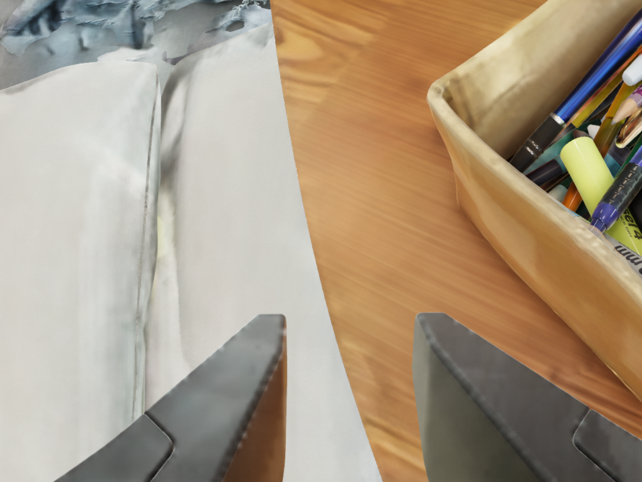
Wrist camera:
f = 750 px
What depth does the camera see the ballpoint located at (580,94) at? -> 372 millimetres
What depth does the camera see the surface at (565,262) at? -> 307 millimetres
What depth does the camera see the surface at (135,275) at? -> 794 millimetres
